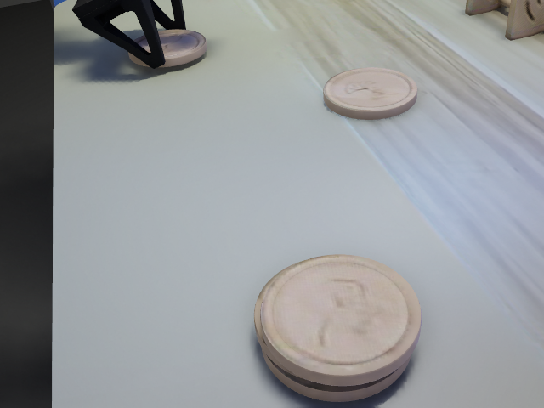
Prompt: Estimate the distance from the camera to the spot at (319, 295). No need to be exact. Reply in plain English.
Response: I'd say 31 centimetres.

Prompt: Which is the closer of the two, the spot at (17, 371) or the round coaster at (172, 47)? Reply in plain English.
Response: Pretty sure it's the round coaster at (172, 47).

Prompt: What depth would a depth sensor at the camera report for the spot at (25, 248)? No need to be exact. Reply in plain English.
Response: Around 155 centimetres.

Prompt: What is the distance between the camera and the spot at (144, 19)? No need to be exact. Reply in plain English.
Response: About 54 centimetres.

Prompt: Checking: how far is the spot at (24, 297) from my camera right now? No need to be exact. Reply in plain English.
Response: The spot at (24, 297) sits about 141 centimetres away.

